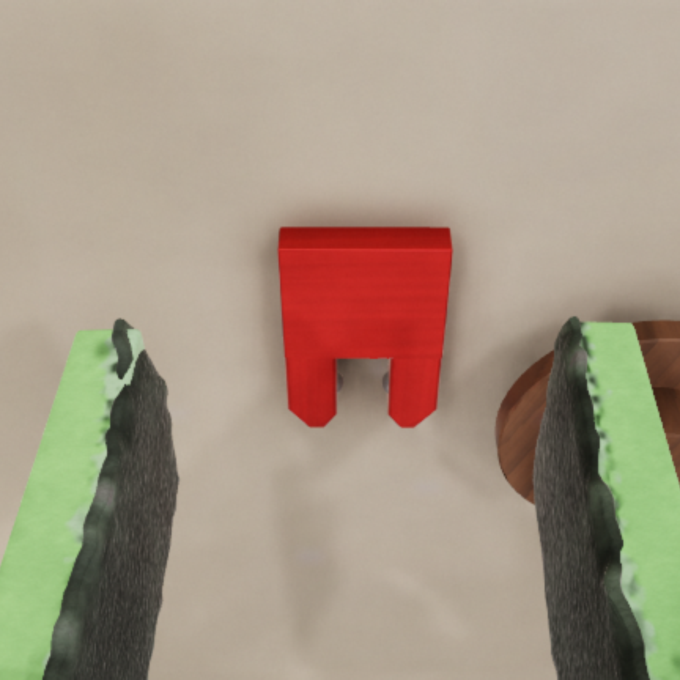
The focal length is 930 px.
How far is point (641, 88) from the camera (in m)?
0.106
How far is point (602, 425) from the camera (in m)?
0.078
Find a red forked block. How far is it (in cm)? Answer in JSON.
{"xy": [328, 291], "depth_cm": 12.0}
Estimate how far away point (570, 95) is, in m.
0.107
